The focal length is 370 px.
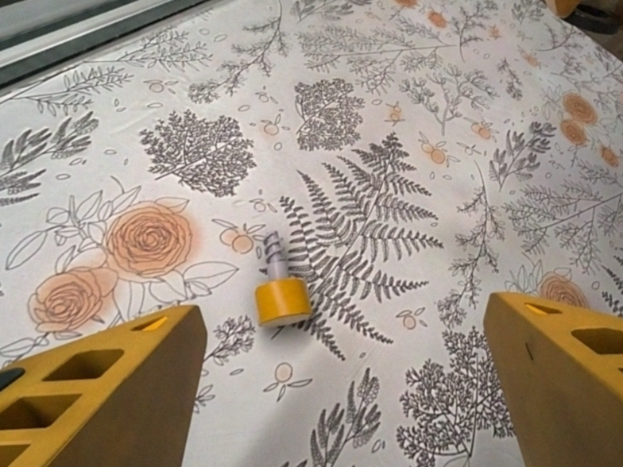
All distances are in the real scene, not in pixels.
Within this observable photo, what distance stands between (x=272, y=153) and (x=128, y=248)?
0.311 ft

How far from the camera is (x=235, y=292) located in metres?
0.189

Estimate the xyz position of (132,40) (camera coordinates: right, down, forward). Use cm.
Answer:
(-11.4, -12.3, 23.6)

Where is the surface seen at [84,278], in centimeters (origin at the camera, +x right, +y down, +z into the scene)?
(-10.2, 2.0, 17.6)

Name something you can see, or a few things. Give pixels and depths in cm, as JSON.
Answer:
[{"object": "yellow fastener", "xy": [272, 304], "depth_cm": 16.8}]

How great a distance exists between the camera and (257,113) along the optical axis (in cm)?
23.7

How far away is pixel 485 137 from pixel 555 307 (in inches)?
9.49

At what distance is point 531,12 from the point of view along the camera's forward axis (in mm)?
392

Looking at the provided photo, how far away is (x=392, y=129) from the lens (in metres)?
0.262

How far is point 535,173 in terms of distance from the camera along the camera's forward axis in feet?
0.925

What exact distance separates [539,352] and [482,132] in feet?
0.842

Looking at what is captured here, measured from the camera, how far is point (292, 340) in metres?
0.187

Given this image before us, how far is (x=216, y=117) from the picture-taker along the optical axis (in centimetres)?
22.8

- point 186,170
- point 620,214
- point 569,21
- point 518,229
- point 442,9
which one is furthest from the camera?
point 442,9

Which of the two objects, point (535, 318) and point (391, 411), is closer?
point (535, 318)

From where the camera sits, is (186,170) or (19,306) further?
(186,170)

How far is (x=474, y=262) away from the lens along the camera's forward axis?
233mm

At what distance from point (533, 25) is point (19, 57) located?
0.460 metres
